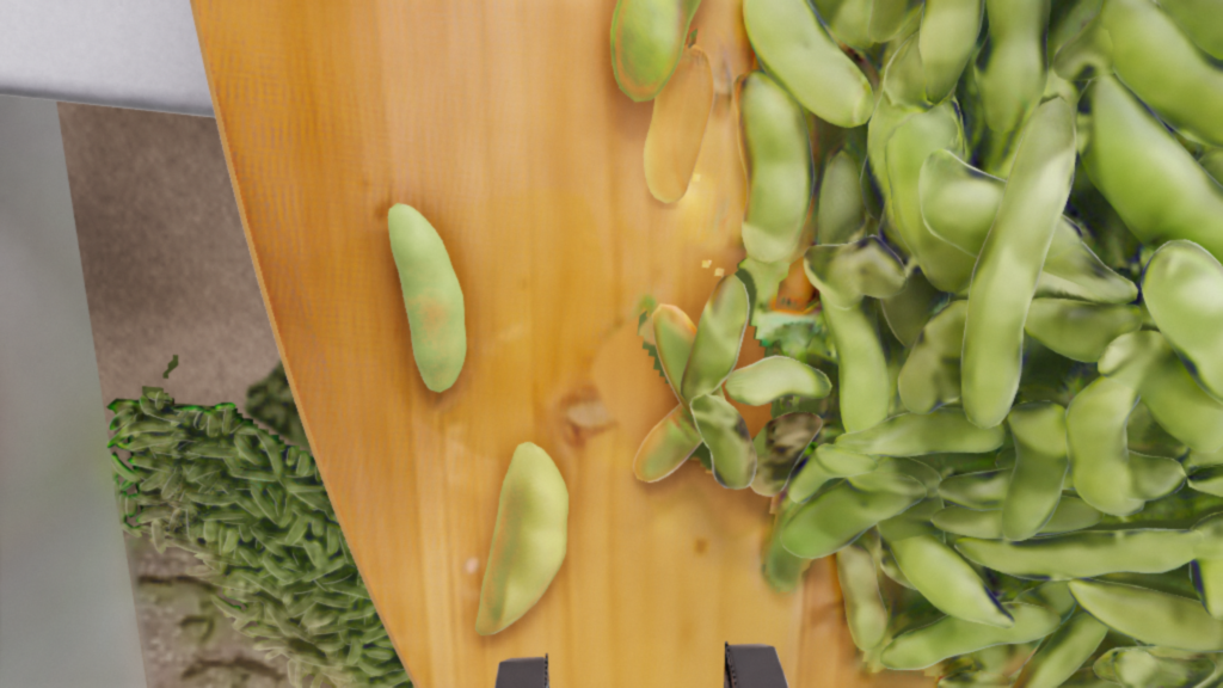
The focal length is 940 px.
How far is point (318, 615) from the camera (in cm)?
108.6
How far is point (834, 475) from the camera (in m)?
0.21
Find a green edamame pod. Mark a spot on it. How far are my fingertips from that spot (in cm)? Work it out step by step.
Where the fingertips would meet: pixel (636, 680), depth ≈ 17.1 cm
Green edamame pod: pixel (517, 550), depth ≈ 22.9 cm
Forward = object depth - fingertip depth = 22.9 - 17.1 = 5.8 cm
Right of the fingertips ≈ -2.7 cm
Down from the fingertips ≈ -1.1 cm
Total distance = √(forward² + right² + down²) = √(5.8² + (-2.7)² + (-1.1)²) = 6.5 cm
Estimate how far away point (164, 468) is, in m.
1.02
